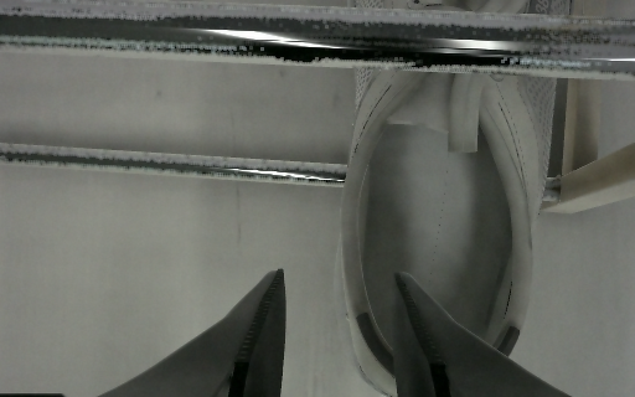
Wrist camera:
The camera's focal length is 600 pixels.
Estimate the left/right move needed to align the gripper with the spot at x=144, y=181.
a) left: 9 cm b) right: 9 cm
a
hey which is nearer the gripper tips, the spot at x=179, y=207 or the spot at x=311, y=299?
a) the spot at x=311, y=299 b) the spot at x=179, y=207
a
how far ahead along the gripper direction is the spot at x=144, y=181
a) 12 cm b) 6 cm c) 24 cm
a
